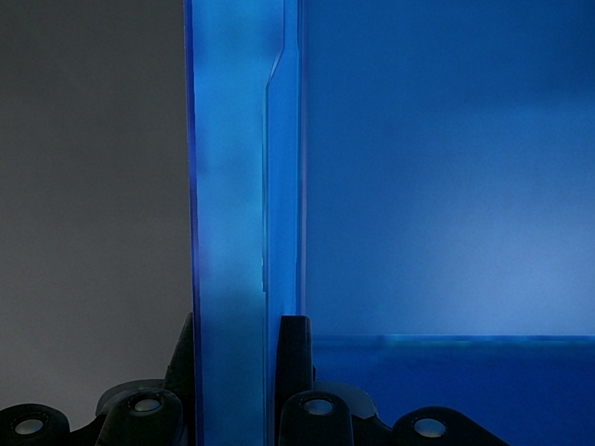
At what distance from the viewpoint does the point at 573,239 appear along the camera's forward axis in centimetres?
26.7

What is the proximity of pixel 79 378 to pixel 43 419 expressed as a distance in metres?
0.199

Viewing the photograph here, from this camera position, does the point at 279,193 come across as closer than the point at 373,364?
Yes

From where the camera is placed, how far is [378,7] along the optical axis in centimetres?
24.3

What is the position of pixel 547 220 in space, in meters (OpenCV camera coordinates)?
(0.097, -0.001, 0.265)

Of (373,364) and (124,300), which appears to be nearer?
(373,364)

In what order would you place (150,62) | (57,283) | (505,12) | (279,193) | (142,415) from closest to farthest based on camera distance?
1. (142,415)
2. (279,193)
3. (505,12)
4. (150,62)
5. (57,283)

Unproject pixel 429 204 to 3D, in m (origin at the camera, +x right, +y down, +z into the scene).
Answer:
(0.050, -0.007, 0.262)

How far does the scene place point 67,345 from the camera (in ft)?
0.977

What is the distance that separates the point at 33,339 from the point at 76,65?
0.118 meters

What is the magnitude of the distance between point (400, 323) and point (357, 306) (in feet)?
0.061

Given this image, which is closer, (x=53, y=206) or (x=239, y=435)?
(x=239, y=435)

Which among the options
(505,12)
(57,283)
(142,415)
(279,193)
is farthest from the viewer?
(57,283)

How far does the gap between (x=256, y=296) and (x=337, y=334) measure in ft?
0.542

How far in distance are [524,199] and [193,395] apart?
0.178 m

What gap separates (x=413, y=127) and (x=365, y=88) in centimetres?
2.3

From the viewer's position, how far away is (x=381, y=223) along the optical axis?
264mm

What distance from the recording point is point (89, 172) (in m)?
0.276

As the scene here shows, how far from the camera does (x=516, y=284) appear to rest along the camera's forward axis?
0.892ft

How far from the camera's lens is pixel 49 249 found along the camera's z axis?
28.5 centimetres

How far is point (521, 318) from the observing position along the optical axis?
27.6 cm

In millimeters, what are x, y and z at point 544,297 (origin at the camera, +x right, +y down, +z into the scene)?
(98, 30, 274)

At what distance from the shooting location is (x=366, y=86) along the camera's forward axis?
0.821ft
